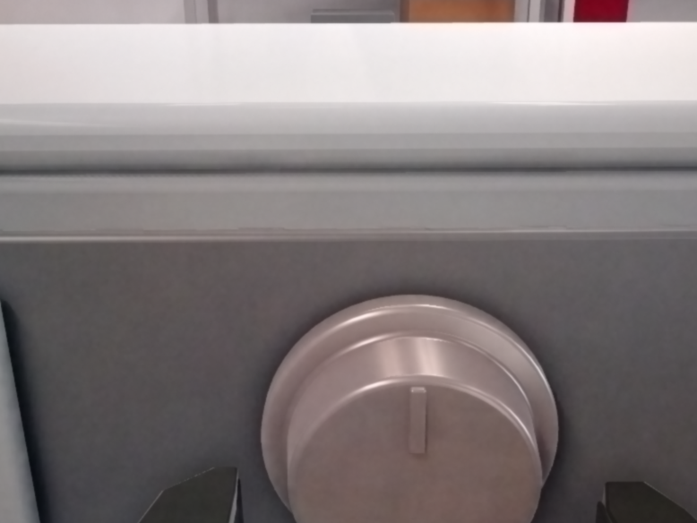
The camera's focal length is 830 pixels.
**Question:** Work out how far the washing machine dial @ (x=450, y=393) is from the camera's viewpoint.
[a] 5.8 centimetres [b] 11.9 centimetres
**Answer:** [b]

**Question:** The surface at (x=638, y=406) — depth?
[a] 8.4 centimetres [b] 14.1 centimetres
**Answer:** [b]

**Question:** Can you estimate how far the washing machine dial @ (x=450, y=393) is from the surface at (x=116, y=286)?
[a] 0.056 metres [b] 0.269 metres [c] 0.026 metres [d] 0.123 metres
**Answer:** [a]

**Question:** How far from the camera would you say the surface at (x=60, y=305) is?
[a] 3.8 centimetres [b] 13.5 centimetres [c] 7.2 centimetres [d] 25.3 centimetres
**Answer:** [b]

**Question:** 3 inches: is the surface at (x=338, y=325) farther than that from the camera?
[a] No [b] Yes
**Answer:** [b]

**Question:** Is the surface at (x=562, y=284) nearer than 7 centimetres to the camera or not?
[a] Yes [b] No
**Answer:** [b]

